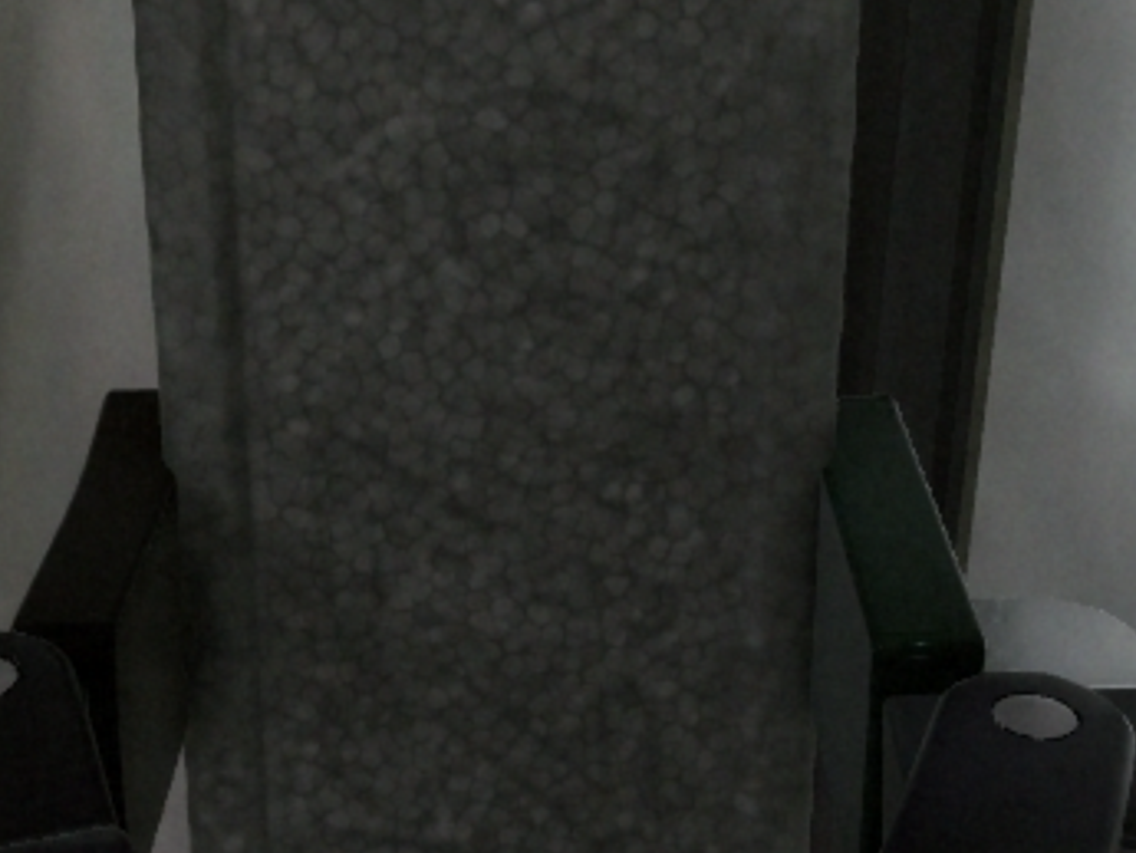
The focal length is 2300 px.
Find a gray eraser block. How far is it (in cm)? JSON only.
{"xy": [568, 242], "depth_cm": 16.0}
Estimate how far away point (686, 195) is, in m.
0.16
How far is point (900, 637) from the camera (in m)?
0.15
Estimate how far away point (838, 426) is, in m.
0.17
